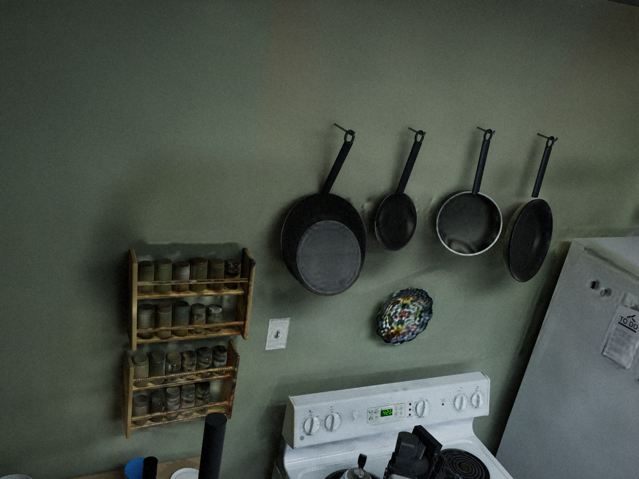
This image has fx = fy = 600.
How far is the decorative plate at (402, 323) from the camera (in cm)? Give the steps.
Actual size ~ 21.1 cm
Opposite edges: (380, 336), (428, 295)
Apparent size = sqrt((428 - 380)**2 + (336 - 295)**2) = 63 px
Depth = focal length * actual size / apparent size = 600 * 21.1 / 63 = 201.0 cm
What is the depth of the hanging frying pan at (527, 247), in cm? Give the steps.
Actual size ~ 27.4 cm
Opposite edges: (517, 280), (537, 199)
Apparent size = sqrt((537 - 517)**2 + (280 - 199)**2) = 83 px
Depth = focal length * actual size / apparent size = 600 * 27.4 / 83 = 198.1 cm
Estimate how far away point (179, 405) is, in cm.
182.0
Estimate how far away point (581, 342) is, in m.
2.040
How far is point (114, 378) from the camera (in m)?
1.691
